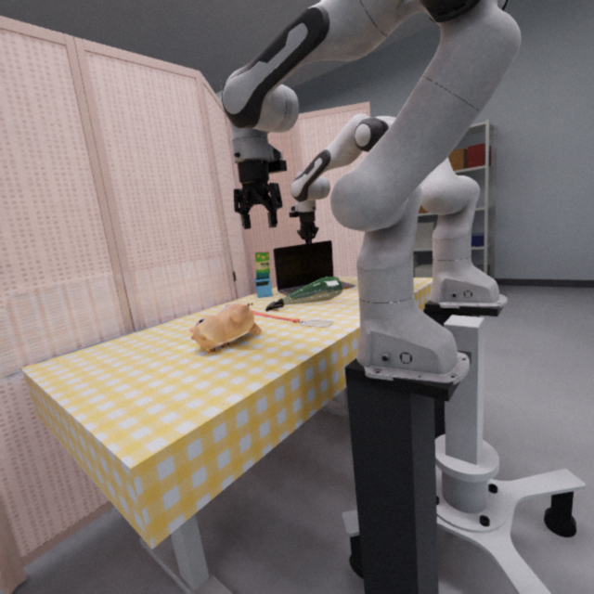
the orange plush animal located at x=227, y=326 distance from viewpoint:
931 millimetres
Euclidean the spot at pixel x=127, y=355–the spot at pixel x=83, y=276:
408 millimetres
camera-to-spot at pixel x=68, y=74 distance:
1100 millimetres
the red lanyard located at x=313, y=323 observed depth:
1063 millimetres
